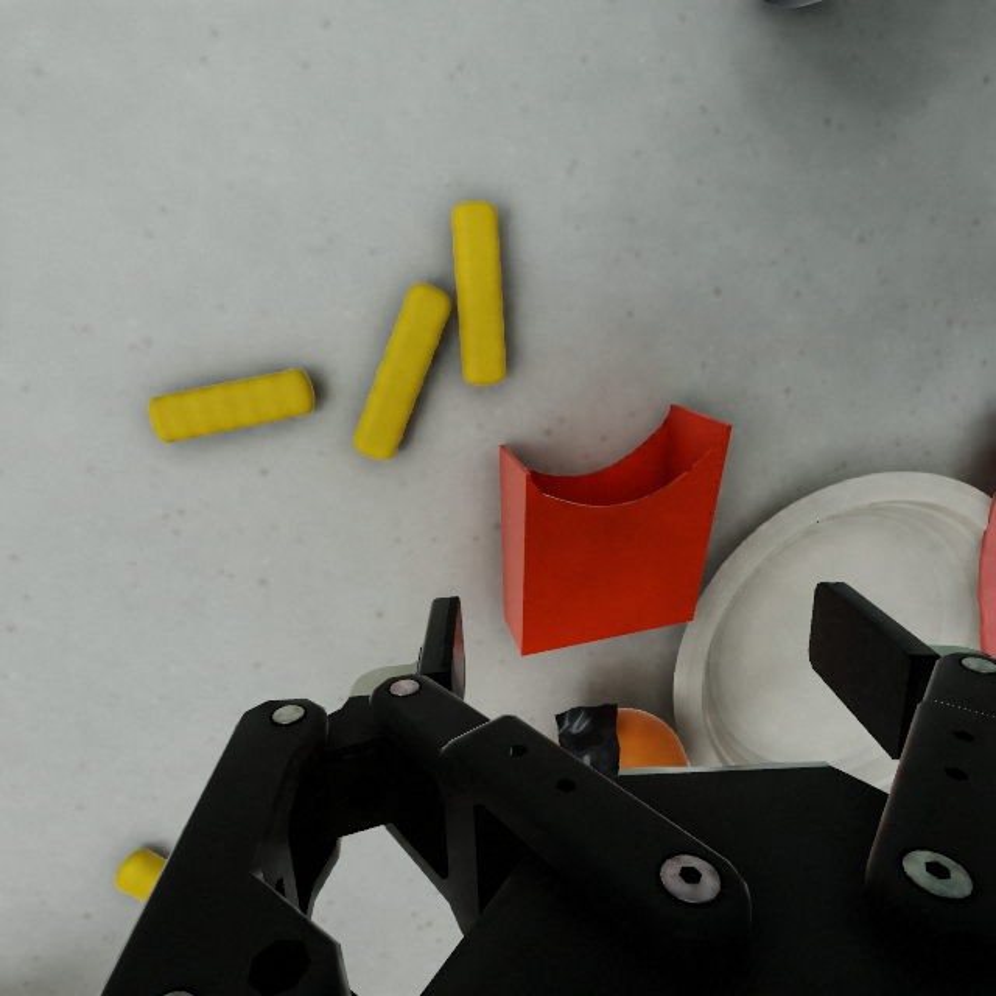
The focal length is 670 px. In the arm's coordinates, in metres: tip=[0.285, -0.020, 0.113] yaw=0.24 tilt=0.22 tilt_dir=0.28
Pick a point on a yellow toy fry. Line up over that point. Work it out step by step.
Yellow toy fry: at (487, 344)
Spot straight below the gripper: (579, 555)
Gap right in the picture ≈ -0.022 m
Gap up in the picture ≈ 0.063 m
Picture right, in the arm's axes = (cos(yaw), sin(yaw)) = (cos(0.24), sin(0.24)) = (0.971, 0.238)
Picture up, in the arm's axes = (-sin(yaw), cos(yaw)) = (-0.238, 0.971)
Move = gap right * picture right + gap up * picture up = -0.022 * (0.971, 0.238) + 0.063 * (-0.238, 0.971) = (-0.036, 0.056) m
Goal = tip + move = (0.285, -0.020) + (-0.036, 0.056) = (0.249, 0.036) m
Length of the move = sqrt((-0.036)^2 + 0.056^2) = 0.067 m
Lined up before moving (within 0.02 m)? 0.067 >= 0.02, so no
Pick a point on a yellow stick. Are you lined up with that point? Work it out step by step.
Yellow stick: at (176, 416)
Spot straight below the gripper: (579, 555)
Gap right in the picture ≈ -0.112 m
Gap up in the picture ≈ 0.048 m
Picture right, in the arm's axes = (cos(yaw), sin(yaw)) = (cos(0.24), sin(0.24)) = (0.971, 0.238)
Picture up, in the arm's axes = (-sin(yaw), cos(yaw)) = (-0.238, 0.971)
Move = gap right * picture right + gap up * picture up = -0.112 * (0.971, 0.238) + 0.048 * (-0.238, 0.971) = (-0.120, 0.020) m
Goal = tip + move = (0.285, -0.020) + (-0.120, 0.020) = (0.165, 0.000) m
Length of the move = sqrt((-0.120)^2 + 0.020^2) = 0.122 m
Lined up (within 0.02 m)? 0.122 >= 0.02, so no
